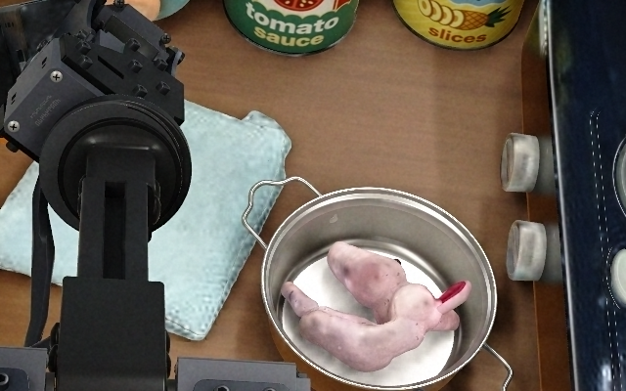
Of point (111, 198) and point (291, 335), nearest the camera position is point (111, 198).
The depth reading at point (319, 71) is 113 cm.
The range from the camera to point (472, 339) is 104 cm.
